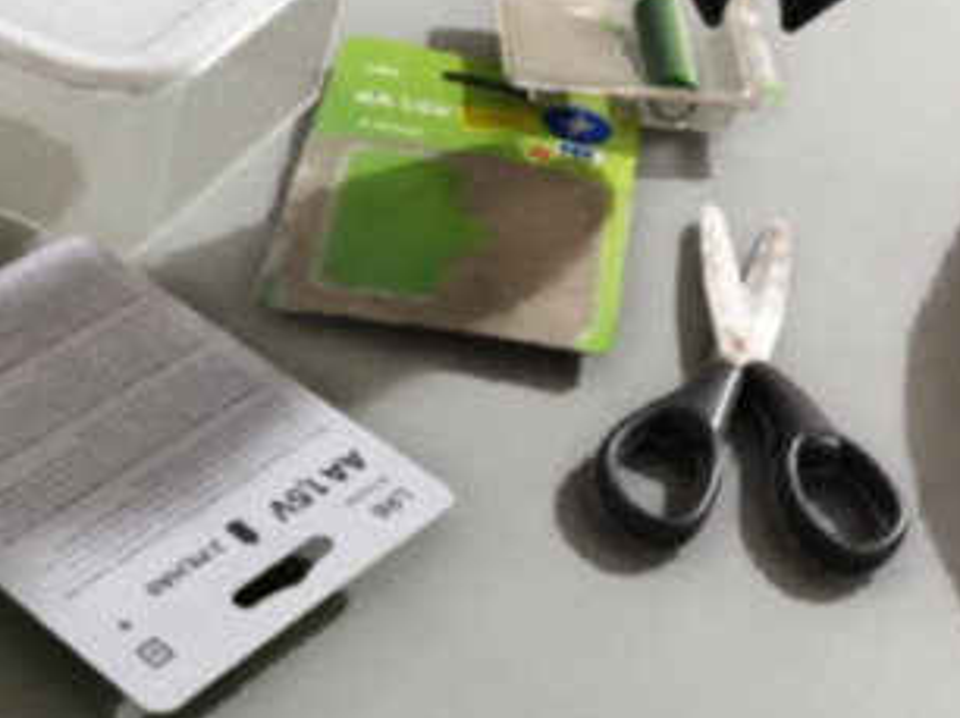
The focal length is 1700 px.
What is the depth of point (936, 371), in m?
0.41
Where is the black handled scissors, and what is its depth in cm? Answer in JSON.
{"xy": [754, 311], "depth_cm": 41.0}
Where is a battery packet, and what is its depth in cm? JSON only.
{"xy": [183, 453], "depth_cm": 34.3}
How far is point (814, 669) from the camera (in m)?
0.34
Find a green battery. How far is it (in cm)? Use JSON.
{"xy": [654, 17], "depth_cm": 47.9}
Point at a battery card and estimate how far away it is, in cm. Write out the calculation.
Pixel: (412, 152)
Edges: (298, 169), (630, 216)
Span in the image = √((630 − 298)² + (216 − 169)²) = 335 px
True span ≈ 8.5 cm
Distance = focal length × true span ÷ span in the image = 1700 × 8.5 ÷ 335 = 43.1 cm
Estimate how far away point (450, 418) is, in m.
0.38
